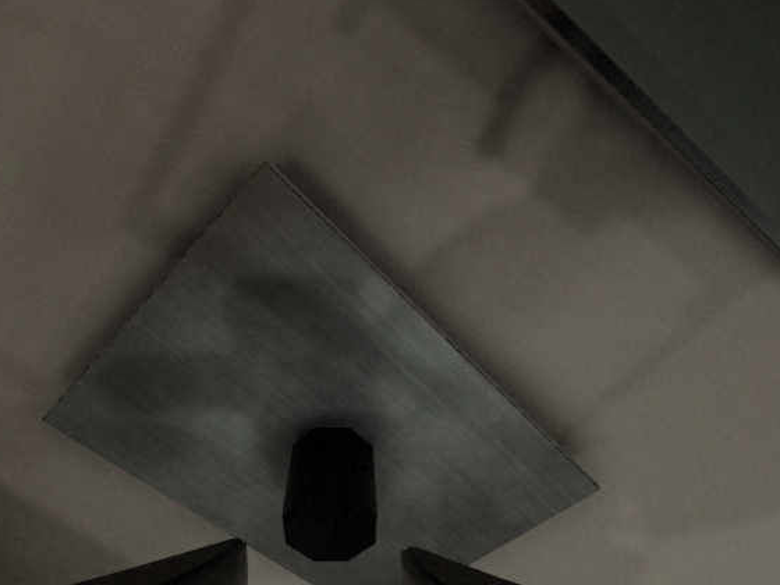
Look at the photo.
Question: Ignoring left-right and up-down, how far ahead of the fingers along the approach axis is the cover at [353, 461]?
Answer: 0.8cm

Question: Give me the depth of the spot at [385, 191].
a: 29.8cm
b: 50.7cm
c: 17.5cm
d: 10.3cm
Answer: d

Question: my fingertips and the spot at [133, 284]: how far apart?
a: 1.0cm
b: 3.8cm
c: 7.4cm
d: 2.0cm
Answer: c

